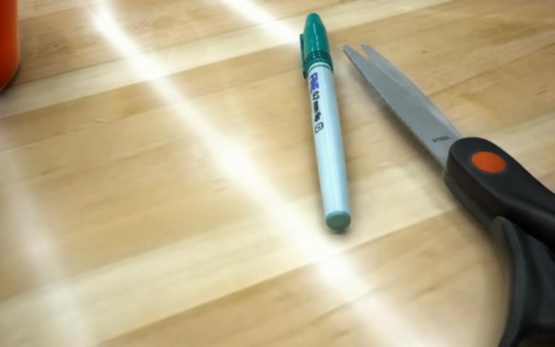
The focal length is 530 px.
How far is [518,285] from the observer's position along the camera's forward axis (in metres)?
0.134

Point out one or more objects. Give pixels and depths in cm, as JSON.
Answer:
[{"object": "marker", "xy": [339, 217], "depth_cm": 16.2}, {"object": "black scissors", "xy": [489, 168], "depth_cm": 16.3}]

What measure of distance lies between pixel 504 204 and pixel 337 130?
6.5 centimetres

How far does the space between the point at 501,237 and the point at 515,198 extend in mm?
12

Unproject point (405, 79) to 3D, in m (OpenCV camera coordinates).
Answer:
(0.053, -0.039, 0.219)

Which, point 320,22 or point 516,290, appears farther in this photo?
point 320,22

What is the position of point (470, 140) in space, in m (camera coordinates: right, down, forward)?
(0.064, -0.011, 0.175)

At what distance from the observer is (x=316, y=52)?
231 millimetres

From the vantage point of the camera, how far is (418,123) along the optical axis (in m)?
0.192

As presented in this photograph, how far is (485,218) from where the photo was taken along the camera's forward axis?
15.9cm

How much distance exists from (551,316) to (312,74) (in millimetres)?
131

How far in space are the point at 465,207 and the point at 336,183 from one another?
4.1 cm

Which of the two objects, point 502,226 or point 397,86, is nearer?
point 502,226

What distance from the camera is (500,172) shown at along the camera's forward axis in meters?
0.163

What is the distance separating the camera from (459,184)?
0.168 metres

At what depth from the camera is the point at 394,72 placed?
223 millimetres

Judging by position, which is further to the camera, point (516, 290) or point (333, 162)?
point (333, 162)

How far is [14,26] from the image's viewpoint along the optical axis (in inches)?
9.59
